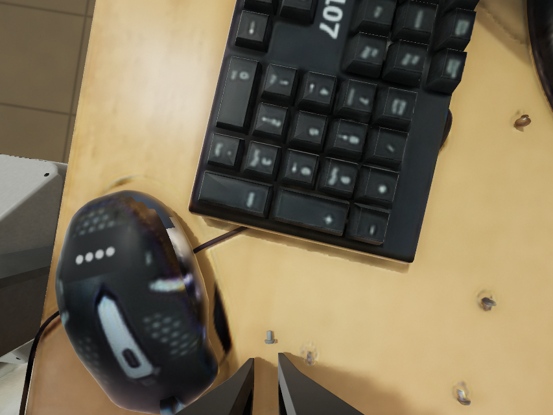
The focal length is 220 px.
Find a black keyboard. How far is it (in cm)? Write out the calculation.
Position in the image: (305, 167)
Edges: (217, 79), (448, 133)
Apparent span = √((448 − 217)² + (133 − 79)²) = 237 px
Real span ≈ 11.9 cm
Depth = focal length × real span / apparent span = 220 × 11.9 / 237 = 11.0 cm
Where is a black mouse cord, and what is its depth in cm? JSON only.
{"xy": [30, 367], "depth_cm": 12.6}
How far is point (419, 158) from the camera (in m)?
0.110
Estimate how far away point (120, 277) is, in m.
0.094
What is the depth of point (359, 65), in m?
0.107
